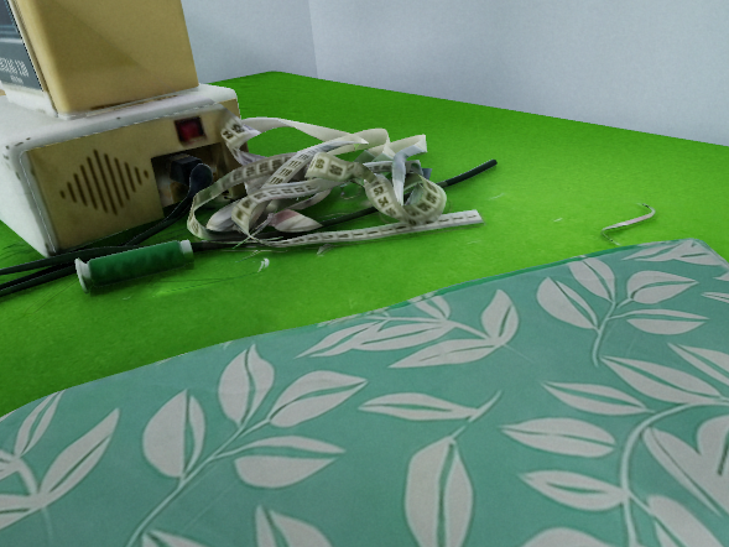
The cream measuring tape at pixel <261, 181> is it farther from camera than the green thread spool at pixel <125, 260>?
yes
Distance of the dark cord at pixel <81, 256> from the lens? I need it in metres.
0.343 m
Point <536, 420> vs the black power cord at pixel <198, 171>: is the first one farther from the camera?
no
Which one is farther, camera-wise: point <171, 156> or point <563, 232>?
point <171, 156>
